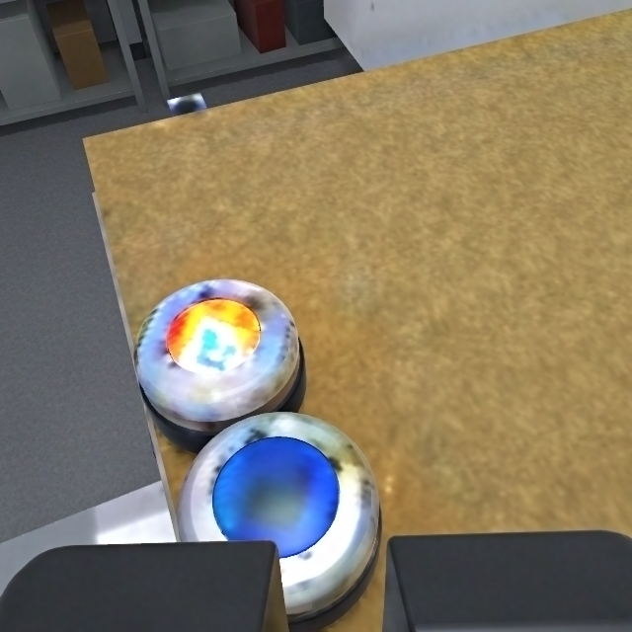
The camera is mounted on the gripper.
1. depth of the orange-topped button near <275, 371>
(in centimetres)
Estimated at 25.2 centimetres.
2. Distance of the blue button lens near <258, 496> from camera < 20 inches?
Yes.
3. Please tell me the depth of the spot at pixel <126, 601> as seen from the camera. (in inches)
I'd estimate 1.8 inches.
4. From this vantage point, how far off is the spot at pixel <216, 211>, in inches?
The camera is 14.4 inches from the spot at pixel <216, 211>.
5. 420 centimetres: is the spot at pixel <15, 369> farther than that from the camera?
No.
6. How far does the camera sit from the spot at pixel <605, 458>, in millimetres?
Depth: 265 millimetres.
